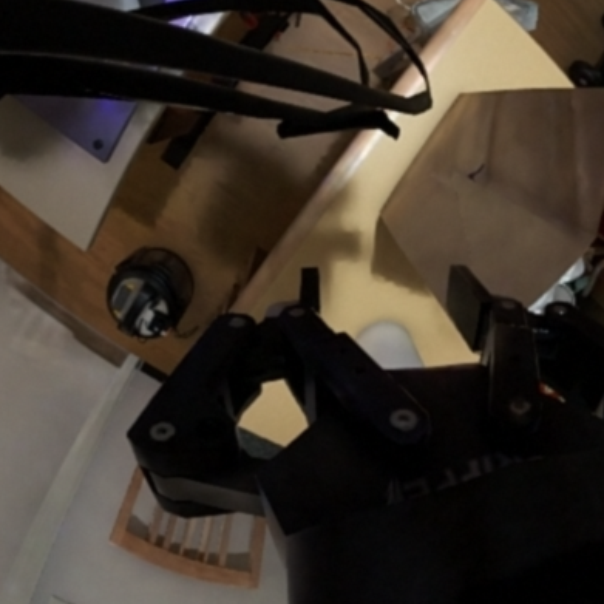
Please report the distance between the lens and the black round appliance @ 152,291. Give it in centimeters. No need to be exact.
120
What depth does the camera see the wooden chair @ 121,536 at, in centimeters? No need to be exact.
91
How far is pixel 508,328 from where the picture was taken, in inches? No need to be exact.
4
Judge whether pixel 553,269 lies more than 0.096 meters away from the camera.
yes
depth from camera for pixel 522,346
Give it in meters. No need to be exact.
0.09
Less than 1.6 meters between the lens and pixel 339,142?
yes
